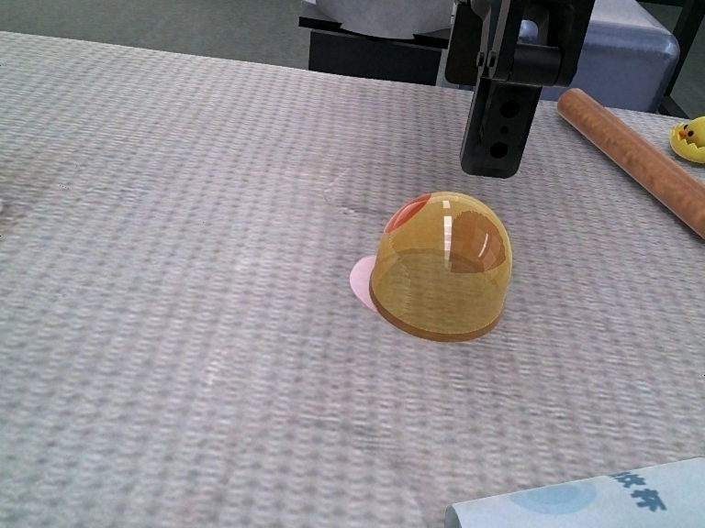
distance the brown wooden stick at pixel x=604, y=129 and pixel x=422, y=47
a. 41.2 cm
b. 24.7 cm
b
What distance separates pixel x=583, y=111 from pixel x=682, y=489?
a. 117.3 cm
b. 56.7 cm
c. 81.6 cm
d. 39.4 cm
d
What is the distance between the translucent yellow dome toy at pixel x=451, y=291 and pixel x=628, y=158, measured point to point?
a. 12.4 cm
b. 24.9 cm
b
